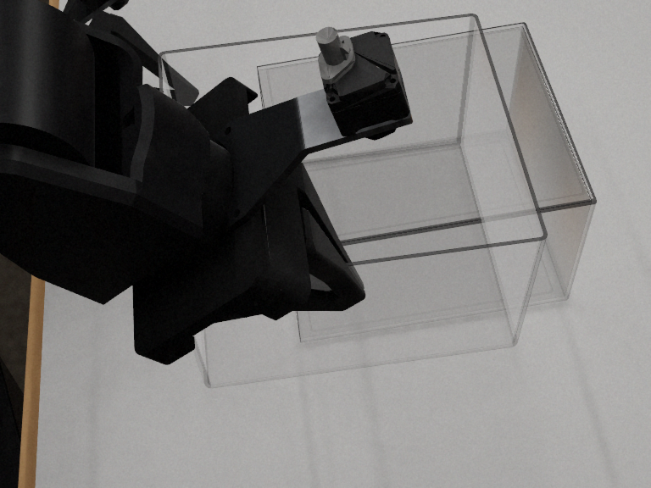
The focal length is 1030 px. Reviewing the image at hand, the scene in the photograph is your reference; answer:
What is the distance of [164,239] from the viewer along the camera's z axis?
347 mm

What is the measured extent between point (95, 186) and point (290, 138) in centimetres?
7.5

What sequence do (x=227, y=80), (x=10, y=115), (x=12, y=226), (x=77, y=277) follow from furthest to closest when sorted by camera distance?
(x=227, y=80)
(x=77, y=277)
(x=12, y=226)
(x=10, y=115)

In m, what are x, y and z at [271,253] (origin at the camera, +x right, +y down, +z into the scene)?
(-0.019, 0.003, 0.366)

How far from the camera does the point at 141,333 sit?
0.39 meters

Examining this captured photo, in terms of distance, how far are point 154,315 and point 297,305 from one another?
0.181 ft

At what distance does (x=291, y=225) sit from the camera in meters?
0.39

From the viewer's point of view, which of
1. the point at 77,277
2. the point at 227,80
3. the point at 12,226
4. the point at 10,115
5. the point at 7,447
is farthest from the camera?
the point at 7,447

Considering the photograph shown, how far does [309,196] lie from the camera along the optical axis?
16.14 inches

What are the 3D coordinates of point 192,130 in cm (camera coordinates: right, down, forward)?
(-4.7, -4.0, 36.1)

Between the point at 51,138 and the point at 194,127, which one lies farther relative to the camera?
the point at 194,127

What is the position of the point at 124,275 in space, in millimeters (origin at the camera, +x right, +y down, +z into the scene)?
(-71, 11, 361)

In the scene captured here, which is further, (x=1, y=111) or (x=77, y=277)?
(x=77, y=277)

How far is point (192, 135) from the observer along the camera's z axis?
1.179ft

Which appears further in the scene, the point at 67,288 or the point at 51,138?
the point at 67,288

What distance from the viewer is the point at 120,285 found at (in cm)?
36.6

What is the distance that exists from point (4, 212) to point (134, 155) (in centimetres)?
4.6

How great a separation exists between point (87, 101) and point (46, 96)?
0.02 metres

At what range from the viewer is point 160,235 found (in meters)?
0.34

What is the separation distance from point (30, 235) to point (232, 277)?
0.07m

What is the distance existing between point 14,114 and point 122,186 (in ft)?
0.13

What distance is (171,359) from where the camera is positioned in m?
0.39

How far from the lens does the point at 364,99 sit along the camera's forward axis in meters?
0.34
